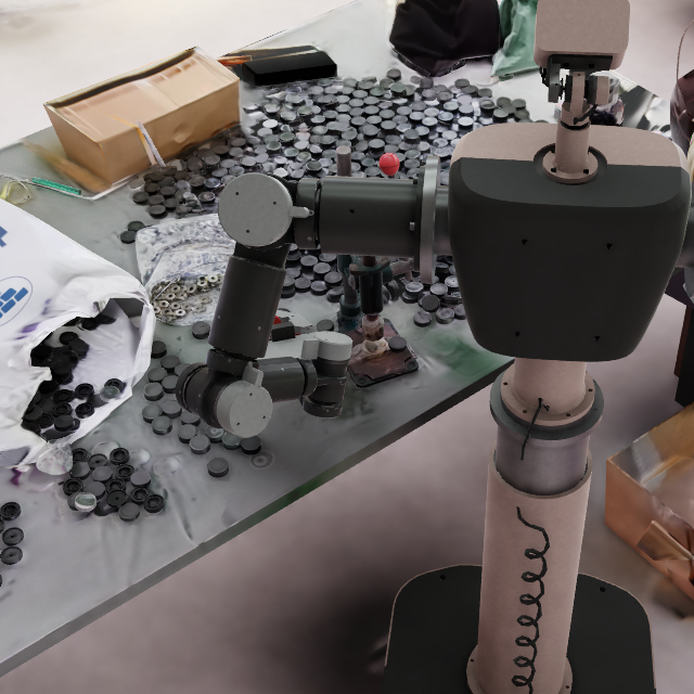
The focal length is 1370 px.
How far from the camera would you say the cardboard box @ column 177, row 121 is in m?
Approximately 2.86 meters.
How long would a straight line from the cardboard box @ column 177, row 121 to the black rectangular block @ column 280, row 69 be in m?
approx 0.35 meters
How much more distant than the point at column 218, row 441 is the black rectangular block @ column 280, row 69 in m?
Around 0.77 meters deeper.
Tell me which of the point at column 422, row 567 and the point at column 172, row 564 is more distant from the lens.
The point at column 422, row 567 is more distant.
From the camera, how far is the point at column 77, row 179 in m?
The point at column 77, row 179 sits about 2.89 meters away.
Which is at a greater distance from the camera, the point at column 364, row 577 or the point at column 49, row 449?
I think the point at column 364, row 577.
For this image, determine the depth of the point at column 28, row 220. I need it in m.
That's 2.62 meters.
